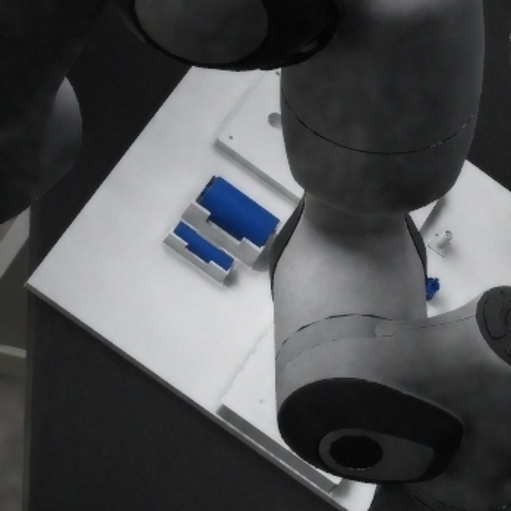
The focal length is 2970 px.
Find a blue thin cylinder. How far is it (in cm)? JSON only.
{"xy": [202, 246], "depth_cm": 225.1}
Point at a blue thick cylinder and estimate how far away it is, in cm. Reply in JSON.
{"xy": [251, 226], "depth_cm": 226.8}
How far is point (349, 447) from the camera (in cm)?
178.8
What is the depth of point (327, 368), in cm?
177.5
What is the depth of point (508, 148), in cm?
251.2
